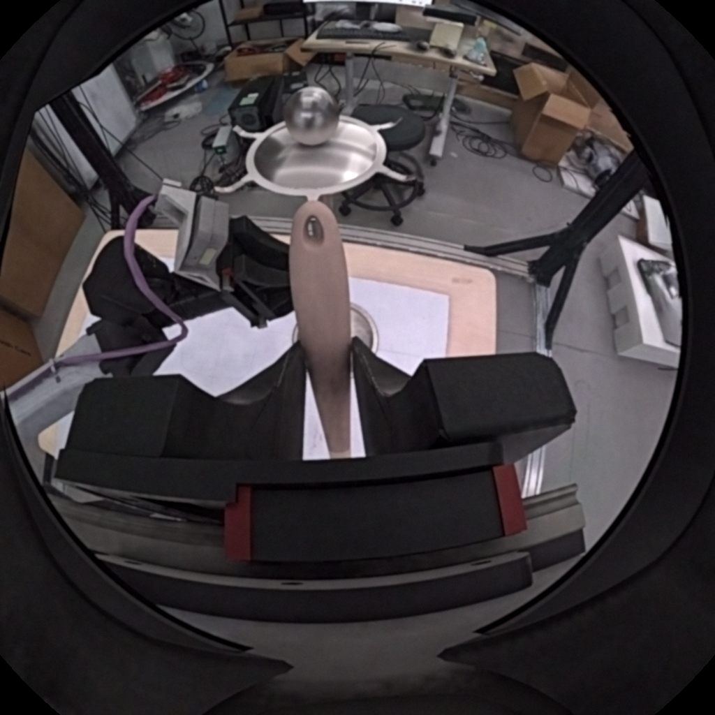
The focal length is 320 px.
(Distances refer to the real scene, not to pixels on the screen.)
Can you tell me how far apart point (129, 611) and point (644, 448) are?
1890 mm

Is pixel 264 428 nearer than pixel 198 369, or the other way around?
pixel 264 428

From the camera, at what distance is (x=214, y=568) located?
0.029 meters

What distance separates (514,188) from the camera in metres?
1.483

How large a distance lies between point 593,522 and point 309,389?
56.24 inches

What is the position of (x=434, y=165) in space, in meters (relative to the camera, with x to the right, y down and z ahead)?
(0.412, -1.026, 1.465)

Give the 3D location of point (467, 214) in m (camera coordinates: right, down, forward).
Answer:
(0.542, -0.704, 1.409)

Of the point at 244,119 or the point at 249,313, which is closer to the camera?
the point at 249,313

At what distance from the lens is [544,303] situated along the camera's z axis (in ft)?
4.103

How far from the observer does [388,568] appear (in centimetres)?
3.0

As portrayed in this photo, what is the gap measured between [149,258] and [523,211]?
175.4cm

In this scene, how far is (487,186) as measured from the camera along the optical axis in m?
1.472

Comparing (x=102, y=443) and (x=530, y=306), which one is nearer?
(x=102, y=443)

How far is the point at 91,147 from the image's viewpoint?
0.809 metres

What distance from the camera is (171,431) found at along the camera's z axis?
3.3 cm

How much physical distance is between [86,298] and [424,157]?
1789mm

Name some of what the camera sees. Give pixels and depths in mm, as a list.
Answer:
- beige ladle [315,298]: 122 mm
- steel utensil stand [325,158]: 161 mm

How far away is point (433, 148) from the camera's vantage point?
1.435 metres
